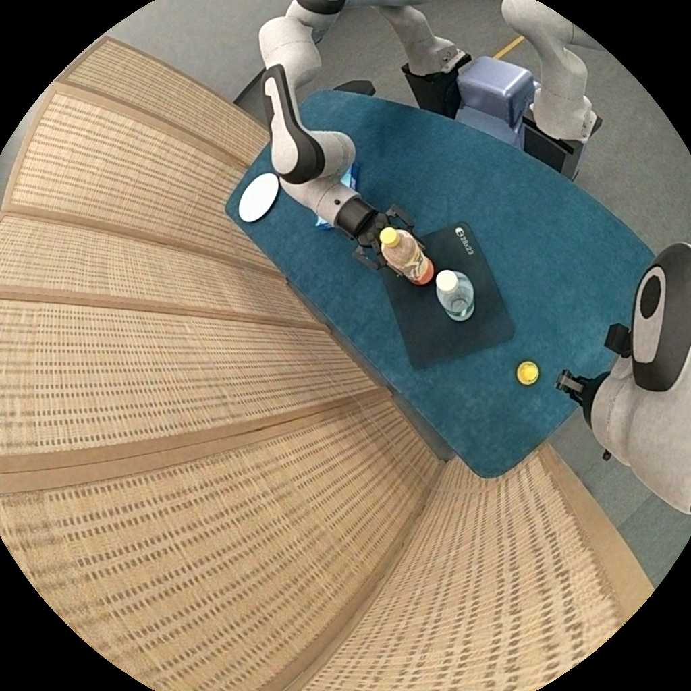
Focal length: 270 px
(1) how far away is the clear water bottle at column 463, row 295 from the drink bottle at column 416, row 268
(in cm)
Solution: The real-world distance between the drink bottle at column 416, row 268 and the clear water bottle at column 463, row 295 is approximately 13.7 centimetres.
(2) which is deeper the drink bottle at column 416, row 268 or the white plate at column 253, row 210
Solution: From the camera's viewpoint, the farther of the drink bottle at column 416, row 268 and the white plate at column 253, row 210 is the white plate.
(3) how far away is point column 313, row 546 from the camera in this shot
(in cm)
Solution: The distance between the lens and point column 313, row 546 is 47.5 centimetres.
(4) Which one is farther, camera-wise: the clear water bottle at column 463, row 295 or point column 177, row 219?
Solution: Out of the clear water bottle at column 463, row 295 and point column 177, row 219, the one further from the camera is point column 177, row 219.
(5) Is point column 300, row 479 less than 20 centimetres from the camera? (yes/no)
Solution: no
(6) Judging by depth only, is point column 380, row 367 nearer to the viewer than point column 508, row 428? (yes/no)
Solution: no
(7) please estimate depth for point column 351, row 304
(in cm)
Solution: Point column 351, row 304 appears at a camera distance of 69.4 centimetres.
